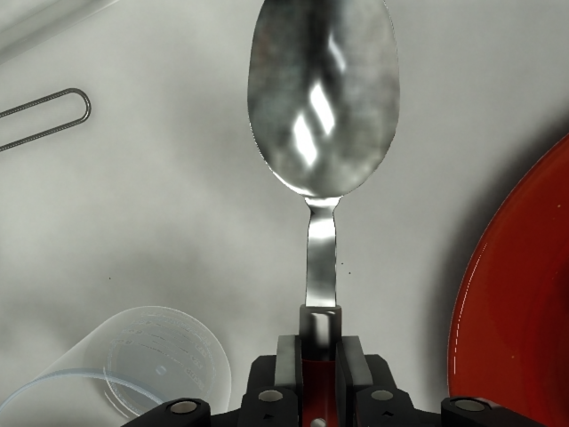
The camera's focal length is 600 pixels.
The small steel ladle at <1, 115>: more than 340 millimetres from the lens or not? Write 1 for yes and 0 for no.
0

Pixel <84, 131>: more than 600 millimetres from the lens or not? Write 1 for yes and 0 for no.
0

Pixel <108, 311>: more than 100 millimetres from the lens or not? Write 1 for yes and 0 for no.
1

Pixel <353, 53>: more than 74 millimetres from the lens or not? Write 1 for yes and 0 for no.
1

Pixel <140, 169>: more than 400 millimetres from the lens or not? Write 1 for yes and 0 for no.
0

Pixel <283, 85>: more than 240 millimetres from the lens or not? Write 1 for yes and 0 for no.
0

